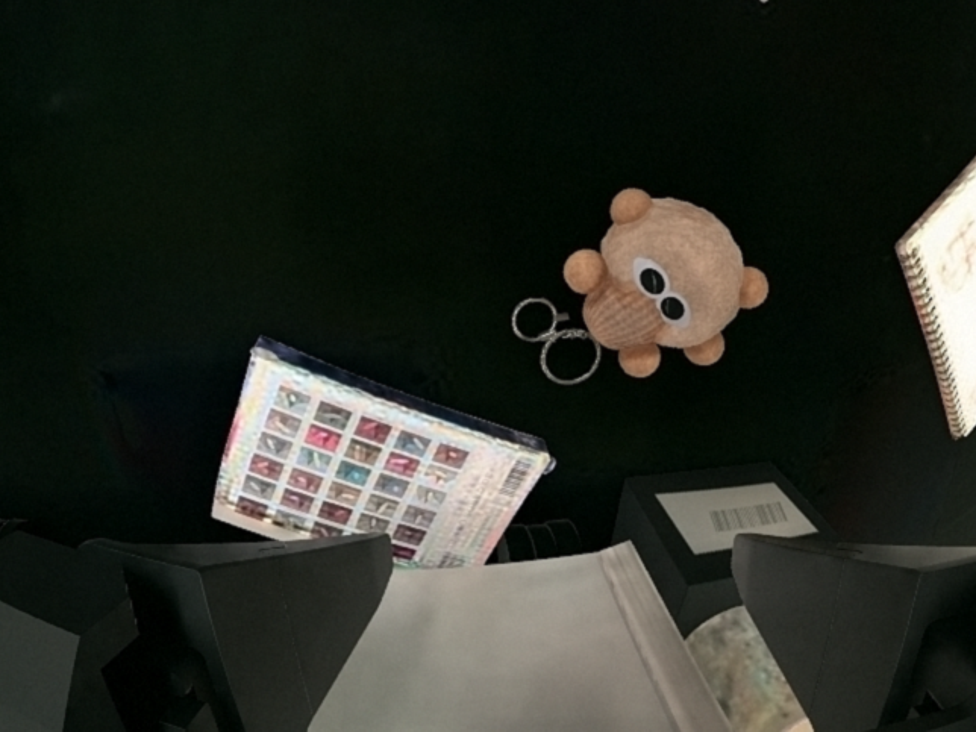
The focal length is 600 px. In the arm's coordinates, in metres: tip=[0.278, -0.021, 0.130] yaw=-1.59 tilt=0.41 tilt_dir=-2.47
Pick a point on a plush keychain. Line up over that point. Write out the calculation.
Plush keychain: pixel (681, 269)
Going straight down, the gripper lands at: (479, 322)
Error right in the picture ≈ 0.074 m
Error up in the picture ≈ 0.034 m
Picture right, in the arm's axes = (cos(yaw), sin(yaw)) = (cos(-1.59), sin(-1.59)) = (-0.019, -1.000)
Picture up, in the arm's axes = (-sin(yaw), cos(yaw)) = (1.000, -0.019)
Move = error right × picture right + error up × picture up = 0.074 × (-0.019, -1.000) + 0.034 × (1.000, -0.019) = (0.033, -0.075) m
Goal = tip + move = (0.278, -0.021) + (0.033, -0.075) = (0.311, -0.096) m
Length of the move = √(0.033² + (-0.075)²) = 0.082 m
Lined up before the move (within 0.02 m)? 0.082 ≥ 0.02, so no
